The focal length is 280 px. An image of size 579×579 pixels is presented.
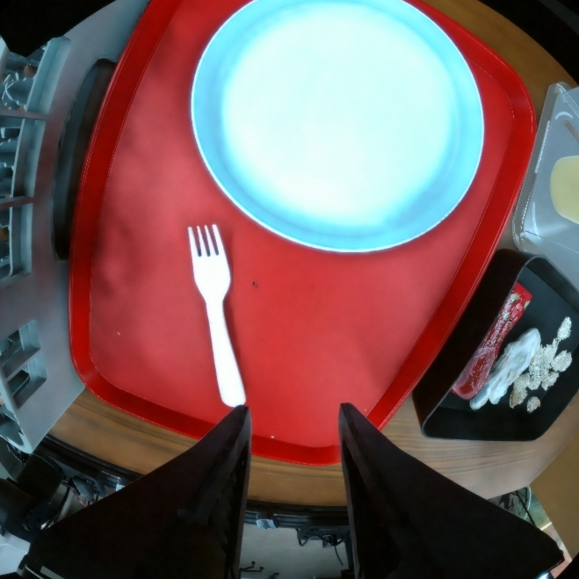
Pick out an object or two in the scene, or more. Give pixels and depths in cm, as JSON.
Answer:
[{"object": "light blue plate", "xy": [355, 65], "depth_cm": 13.8}, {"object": "white crumpled napkin", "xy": [507, 363], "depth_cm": 21.3}, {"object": "white fork", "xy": [218, 285], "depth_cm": 19.1}]

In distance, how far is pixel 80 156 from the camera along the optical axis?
0.158 m

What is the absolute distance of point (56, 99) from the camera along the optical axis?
0.099 meters

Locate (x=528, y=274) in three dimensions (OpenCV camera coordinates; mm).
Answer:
(225, -16, 197)

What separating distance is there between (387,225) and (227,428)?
0.156 meters

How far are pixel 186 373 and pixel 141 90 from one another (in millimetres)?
225

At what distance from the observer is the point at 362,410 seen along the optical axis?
243mm

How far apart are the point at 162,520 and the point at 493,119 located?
0.273 metres

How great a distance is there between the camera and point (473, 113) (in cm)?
13.5

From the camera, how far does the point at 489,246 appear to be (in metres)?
0.173

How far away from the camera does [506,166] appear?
0.159m

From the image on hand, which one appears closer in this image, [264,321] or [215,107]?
[215,107]

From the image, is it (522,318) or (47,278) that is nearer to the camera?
(47,278)

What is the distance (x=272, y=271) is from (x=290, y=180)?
0.205 feet

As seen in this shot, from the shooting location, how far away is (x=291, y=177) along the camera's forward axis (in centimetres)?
16.6

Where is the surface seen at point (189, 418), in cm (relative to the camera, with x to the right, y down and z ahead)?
(-9.7, 12.5, 24.0)

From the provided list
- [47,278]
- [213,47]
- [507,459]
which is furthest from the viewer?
[507,459]

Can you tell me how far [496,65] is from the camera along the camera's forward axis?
0.122 m
